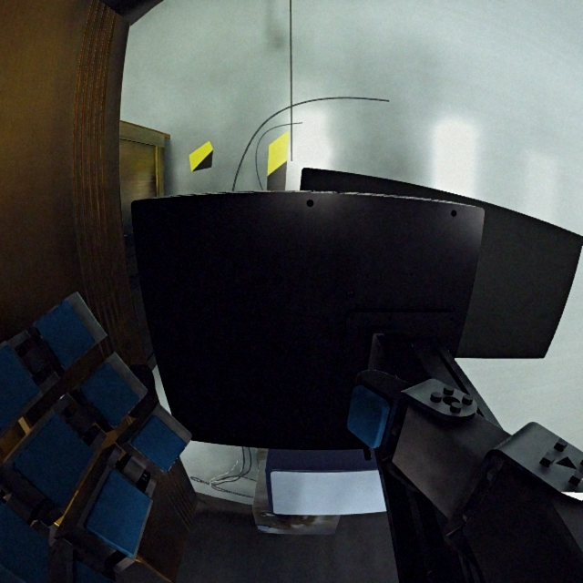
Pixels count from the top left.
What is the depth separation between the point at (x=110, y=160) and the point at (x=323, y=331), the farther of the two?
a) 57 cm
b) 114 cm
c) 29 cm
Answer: c
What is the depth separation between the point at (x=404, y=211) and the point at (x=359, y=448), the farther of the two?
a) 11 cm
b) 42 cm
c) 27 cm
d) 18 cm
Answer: d
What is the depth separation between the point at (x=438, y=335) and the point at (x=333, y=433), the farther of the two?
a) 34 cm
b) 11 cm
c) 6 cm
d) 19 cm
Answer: b
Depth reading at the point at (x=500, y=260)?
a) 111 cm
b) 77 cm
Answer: b
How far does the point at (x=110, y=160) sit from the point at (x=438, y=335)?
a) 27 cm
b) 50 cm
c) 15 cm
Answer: b
